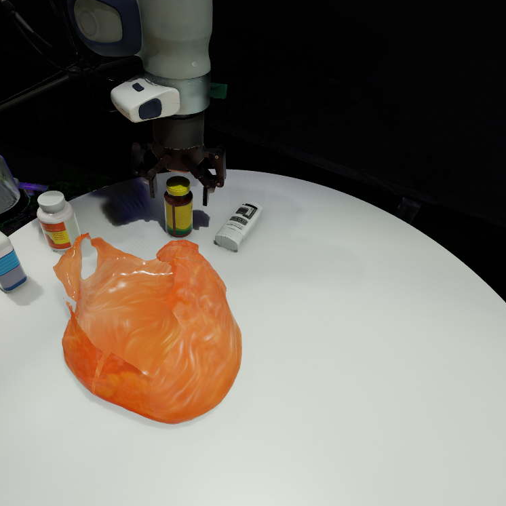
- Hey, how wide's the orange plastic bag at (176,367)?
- 8.4 in.
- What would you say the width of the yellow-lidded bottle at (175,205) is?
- 1.9 in.
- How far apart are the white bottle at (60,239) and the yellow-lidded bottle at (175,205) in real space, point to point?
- 7.9 in.
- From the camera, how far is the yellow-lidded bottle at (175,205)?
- 23.6 in.
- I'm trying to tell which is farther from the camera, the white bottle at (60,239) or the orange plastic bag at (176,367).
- The white bottle.
